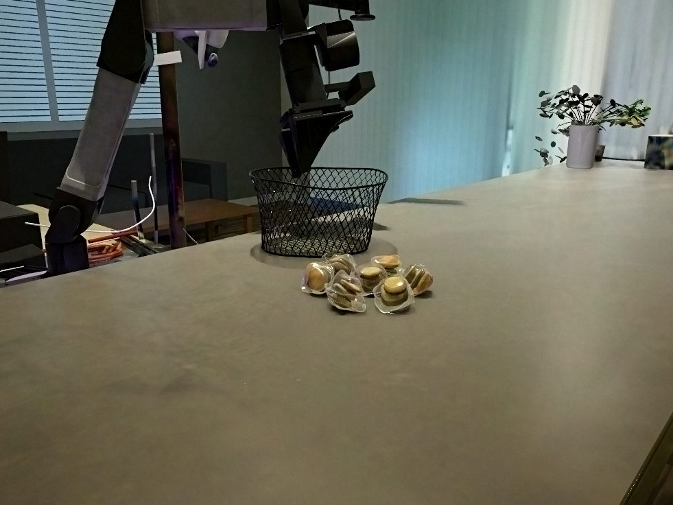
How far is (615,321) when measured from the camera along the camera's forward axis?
1.847 feet

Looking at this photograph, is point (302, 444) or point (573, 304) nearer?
point (302, 444)

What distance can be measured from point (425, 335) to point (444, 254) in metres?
0.290

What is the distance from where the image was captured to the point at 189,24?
33.20 inches

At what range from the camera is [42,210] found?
1713mm

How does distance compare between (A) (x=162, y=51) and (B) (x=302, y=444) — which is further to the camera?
(A) (x=162, y=51)

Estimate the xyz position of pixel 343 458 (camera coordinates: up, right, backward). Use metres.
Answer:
(-0.126, 0.004, -0.346)

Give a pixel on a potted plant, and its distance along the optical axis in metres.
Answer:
(629, 112), 1.694 metres

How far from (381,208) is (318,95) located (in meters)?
0.313

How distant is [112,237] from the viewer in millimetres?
1245

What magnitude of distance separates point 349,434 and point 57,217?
0.683 metres

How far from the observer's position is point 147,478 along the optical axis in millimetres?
326

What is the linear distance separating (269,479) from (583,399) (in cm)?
23.8

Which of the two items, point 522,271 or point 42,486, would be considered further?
point 522,271

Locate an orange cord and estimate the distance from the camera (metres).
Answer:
(118,252), 1.168 metres

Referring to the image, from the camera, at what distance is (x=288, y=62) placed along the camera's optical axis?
881mm

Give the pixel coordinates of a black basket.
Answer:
(267, 248)

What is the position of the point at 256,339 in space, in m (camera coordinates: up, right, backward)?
(-0.079, -0.073, -0.514)

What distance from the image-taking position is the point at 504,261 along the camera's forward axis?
769 millimetres

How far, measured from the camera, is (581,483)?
1.067 ft
